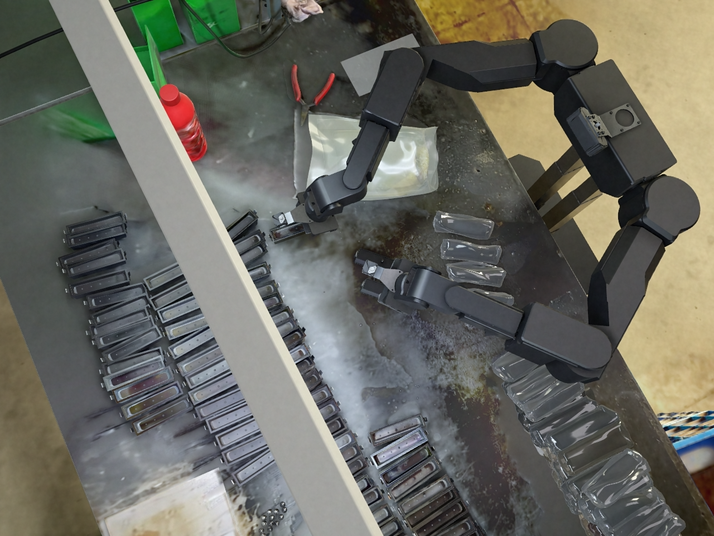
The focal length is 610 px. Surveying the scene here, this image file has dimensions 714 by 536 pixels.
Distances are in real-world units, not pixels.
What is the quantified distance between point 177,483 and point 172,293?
0.414 meters

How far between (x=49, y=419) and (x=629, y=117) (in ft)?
7.058

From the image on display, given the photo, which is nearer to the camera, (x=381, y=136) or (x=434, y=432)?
(x=381, y=136)

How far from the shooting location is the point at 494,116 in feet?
8.910

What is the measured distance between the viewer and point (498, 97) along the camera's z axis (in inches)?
107.91

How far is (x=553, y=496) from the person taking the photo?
1376 mm

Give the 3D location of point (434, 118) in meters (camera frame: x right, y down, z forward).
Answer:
(0.200, -0.388, 1.586)

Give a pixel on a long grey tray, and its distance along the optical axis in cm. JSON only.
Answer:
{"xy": [164, 316], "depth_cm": 137.0}

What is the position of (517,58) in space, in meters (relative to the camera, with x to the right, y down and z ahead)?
(0.341, -0.444, 1.301)

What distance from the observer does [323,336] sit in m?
1.423

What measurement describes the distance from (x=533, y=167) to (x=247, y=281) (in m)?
2.042

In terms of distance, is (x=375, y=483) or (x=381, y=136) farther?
(x=375, y=483)

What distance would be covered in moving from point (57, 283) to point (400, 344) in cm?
80.3

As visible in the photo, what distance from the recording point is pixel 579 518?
136.9 cm

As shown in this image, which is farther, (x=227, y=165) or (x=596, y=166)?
(x=227, y=165)

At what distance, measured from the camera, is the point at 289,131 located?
1.544 metres

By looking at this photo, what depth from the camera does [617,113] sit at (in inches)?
49.73

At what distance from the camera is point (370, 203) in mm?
1513

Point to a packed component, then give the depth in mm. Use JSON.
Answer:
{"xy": [481, 227], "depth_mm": 1484}
